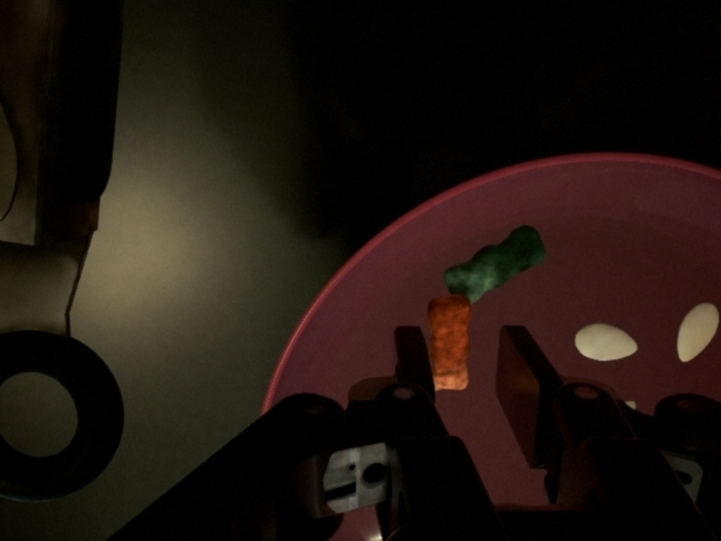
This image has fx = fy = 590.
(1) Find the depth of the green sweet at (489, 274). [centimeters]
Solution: That's 16.7 cm.
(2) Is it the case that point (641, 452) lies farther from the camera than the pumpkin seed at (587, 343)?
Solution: No
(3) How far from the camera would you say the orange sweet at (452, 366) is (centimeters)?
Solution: About 17.2 cm from the camera.
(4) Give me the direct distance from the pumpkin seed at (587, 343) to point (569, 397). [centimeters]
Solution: They're about 6.3 cm apart.
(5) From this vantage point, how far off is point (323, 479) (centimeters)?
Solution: It's roughly 11.4 cm from the lens.
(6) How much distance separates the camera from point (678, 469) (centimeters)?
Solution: It's 11.4 cm away.
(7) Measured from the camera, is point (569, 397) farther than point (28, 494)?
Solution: Yes
